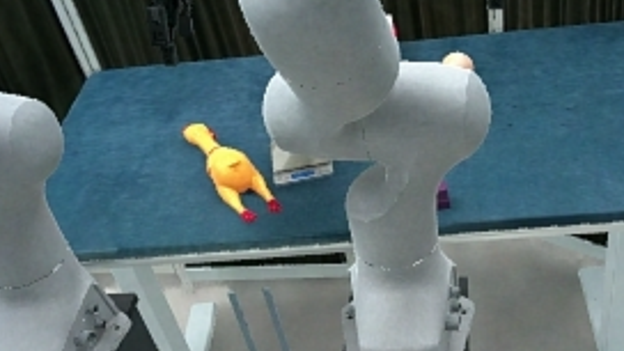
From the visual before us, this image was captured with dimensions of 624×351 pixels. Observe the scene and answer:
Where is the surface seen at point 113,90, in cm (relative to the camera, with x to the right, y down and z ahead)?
(-41.1, -17.4, 176.5)

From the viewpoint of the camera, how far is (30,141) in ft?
3.066

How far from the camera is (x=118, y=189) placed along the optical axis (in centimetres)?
147.0

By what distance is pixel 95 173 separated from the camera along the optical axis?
1.524 metres

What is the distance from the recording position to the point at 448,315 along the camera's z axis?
38.95 inches

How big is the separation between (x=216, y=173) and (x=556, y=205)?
572 mm

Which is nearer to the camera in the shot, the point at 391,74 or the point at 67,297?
the point at 391,74

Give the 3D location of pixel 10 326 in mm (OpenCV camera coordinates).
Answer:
(-390, 200, 1078)

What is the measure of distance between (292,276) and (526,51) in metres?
0.971

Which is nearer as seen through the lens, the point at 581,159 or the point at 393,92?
the point at 393,92

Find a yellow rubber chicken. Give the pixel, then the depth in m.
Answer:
(228, 168), 1.363 m

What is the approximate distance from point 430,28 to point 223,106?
545 millimetres

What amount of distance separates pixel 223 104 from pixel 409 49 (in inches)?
15.97

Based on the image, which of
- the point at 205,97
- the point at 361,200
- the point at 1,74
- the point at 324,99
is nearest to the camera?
the point at 324,99

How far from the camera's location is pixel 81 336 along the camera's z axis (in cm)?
109.2

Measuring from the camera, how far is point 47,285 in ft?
3.540

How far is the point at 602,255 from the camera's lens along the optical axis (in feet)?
6.676

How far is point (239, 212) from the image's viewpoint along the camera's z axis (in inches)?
52.85
